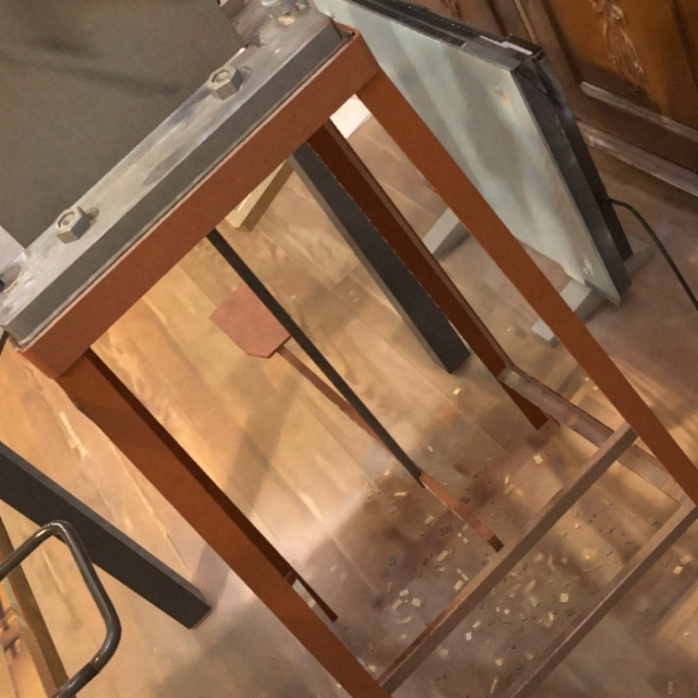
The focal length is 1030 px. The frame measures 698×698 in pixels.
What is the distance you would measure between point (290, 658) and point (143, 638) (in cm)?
31.5

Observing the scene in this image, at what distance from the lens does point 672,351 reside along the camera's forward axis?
1.62 meters

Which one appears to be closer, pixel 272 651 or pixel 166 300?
pixel 272 651

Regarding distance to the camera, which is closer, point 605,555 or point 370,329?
point 605,555

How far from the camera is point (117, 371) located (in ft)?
7.49

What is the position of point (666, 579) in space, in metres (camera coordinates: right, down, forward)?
(0.434, 0.315, 1.406)

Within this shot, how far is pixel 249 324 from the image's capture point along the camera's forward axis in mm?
1486

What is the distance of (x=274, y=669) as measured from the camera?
162.4 centimetres

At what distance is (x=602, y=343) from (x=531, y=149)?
40.0 centimetres

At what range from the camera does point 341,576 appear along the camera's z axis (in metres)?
1.67

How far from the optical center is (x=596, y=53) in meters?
1.63

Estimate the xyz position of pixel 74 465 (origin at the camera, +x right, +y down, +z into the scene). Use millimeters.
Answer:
(-576, 244, 2160)

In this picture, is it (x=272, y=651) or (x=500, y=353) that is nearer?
(x=500, y=353)

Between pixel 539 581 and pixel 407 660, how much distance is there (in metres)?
0.47

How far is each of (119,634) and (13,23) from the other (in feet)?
1.36

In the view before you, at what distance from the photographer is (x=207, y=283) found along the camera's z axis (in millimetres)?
2316

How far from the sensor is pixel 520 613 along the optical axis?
4.853 ft
